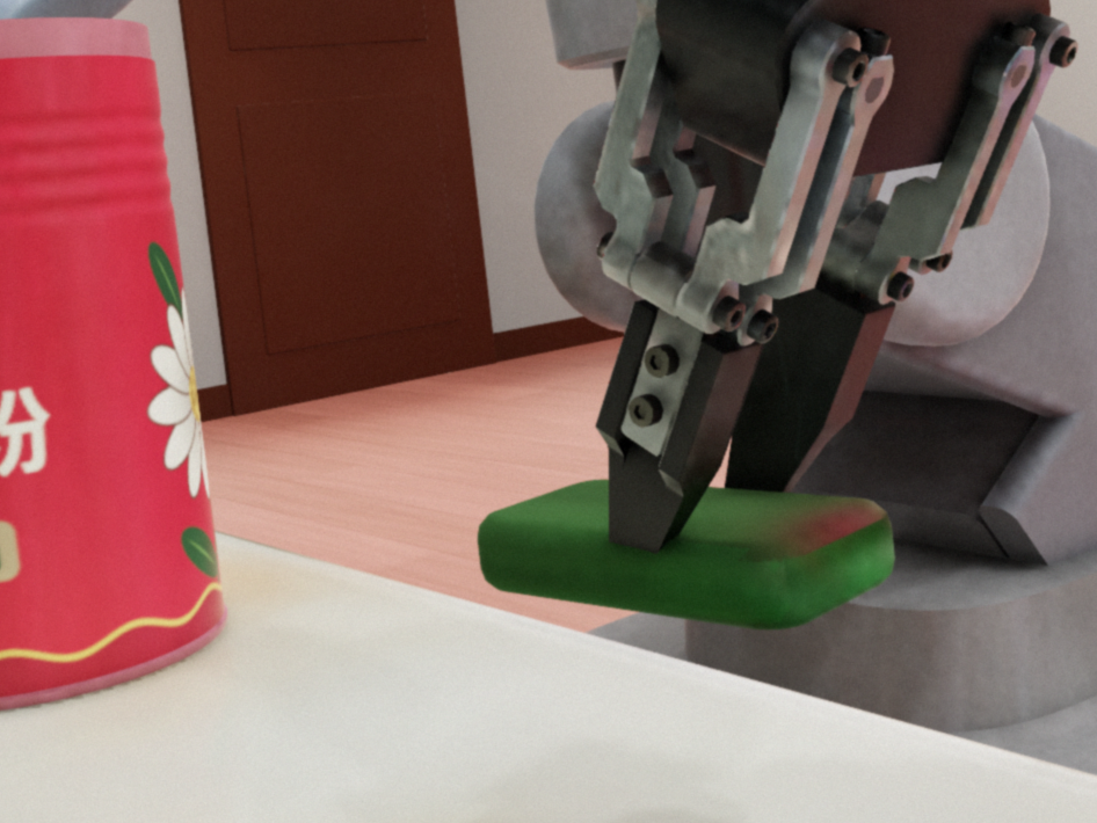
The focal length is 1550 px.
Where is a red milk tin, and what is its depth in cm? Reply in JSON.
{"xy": [38, 419], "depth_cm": 47.6}
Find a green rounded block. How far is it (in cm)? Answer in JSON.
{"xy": [789, 554], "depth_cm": 27.2}
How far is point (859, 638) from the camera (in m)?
0.796
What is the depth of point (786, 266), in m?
0.252
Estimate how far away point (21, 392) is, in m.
0.474
